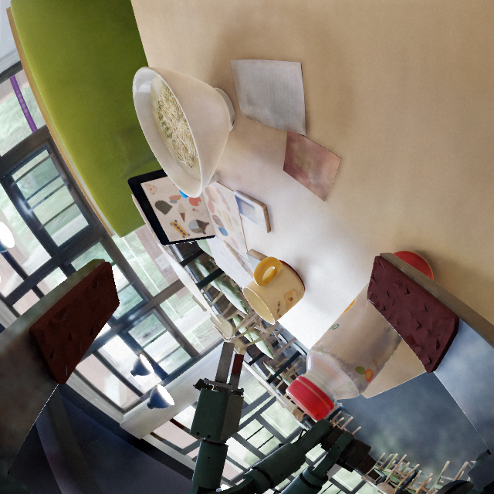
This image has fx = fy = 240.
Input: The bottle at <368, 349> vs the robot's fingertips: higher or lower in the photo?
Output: lower
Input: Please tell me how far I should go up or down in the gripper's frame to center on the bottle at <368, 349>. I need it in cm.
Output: down 8.9
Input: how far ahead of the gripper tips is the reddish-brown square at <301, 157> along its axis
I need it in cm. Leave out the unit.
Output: 22.5
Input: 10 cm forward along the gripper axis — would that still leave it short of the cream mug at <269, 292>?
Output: yes
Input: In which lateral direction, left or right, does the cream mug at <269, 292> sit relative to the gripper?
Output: right
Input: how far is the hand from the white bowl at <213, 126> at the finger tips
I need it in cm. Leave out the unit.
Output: 24.2
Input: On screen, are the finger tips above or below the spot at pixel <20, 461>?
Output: above
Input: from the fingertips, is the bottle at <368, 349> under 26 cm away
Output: yes
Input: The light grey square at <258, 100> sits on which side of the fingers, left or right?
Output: right
